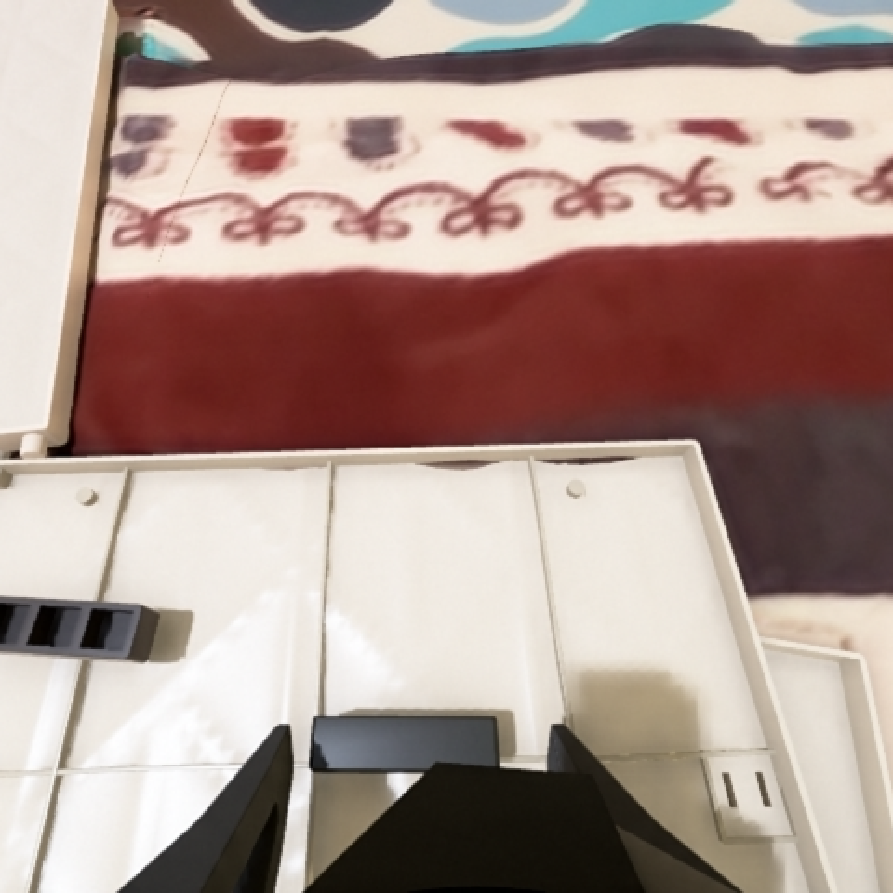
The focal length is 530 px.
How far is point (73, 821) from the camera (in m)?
0.137
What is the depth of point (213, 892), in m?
0.077
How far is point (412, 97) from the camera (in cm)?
26.7
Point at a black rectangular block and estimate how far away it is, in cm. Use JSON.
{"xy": [408, 735], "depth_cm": 12.3}
